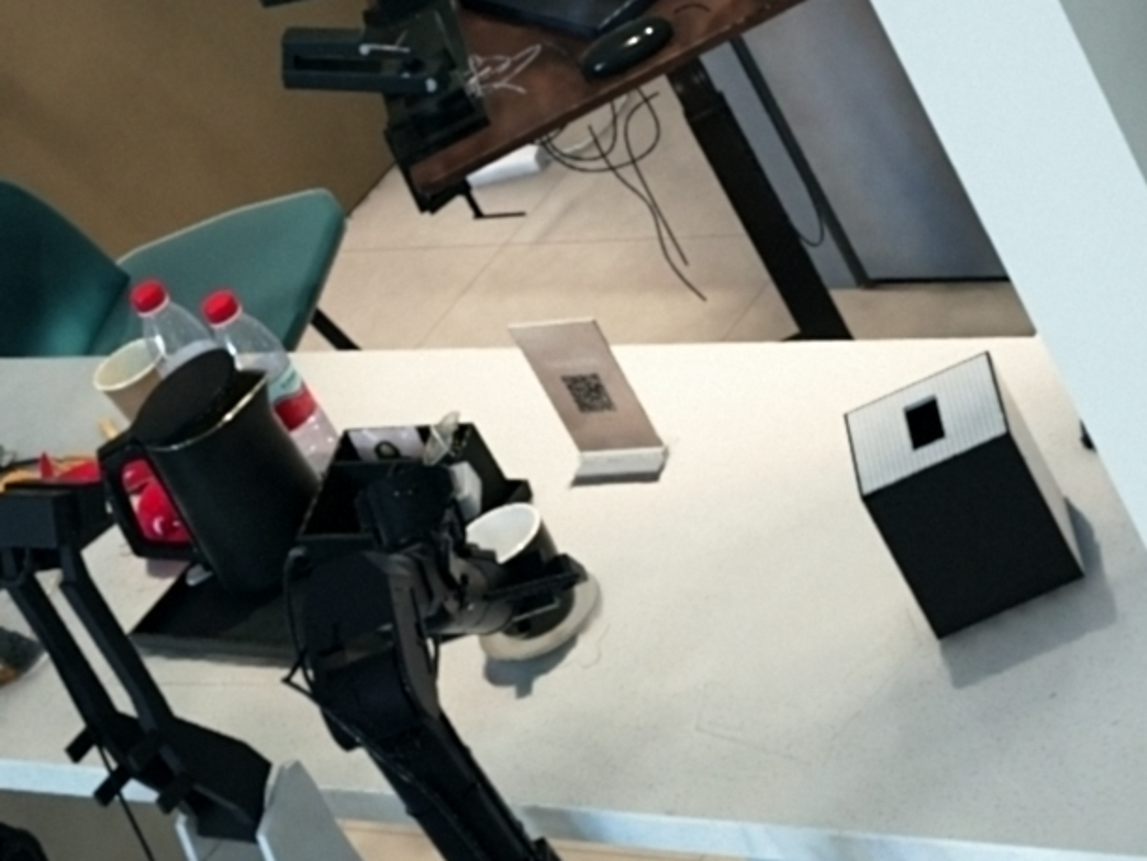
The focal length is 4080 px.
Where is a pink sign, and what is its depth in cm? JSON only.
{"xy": [585, 357], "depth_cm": 363.0}
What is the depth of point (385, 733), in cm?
278.6
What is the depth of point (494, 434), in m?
3.844
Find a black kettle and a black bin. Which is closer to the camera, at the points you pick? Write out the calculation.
Black kettle: pixel (180, 430), depth ≈ 369.3 cm
Black bin: pixel (942, 531), depth ≈ 319.8 cm
Depths: 319.8 < 369.3
Closer to the camera: black bin
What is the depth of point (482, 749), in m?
3.418
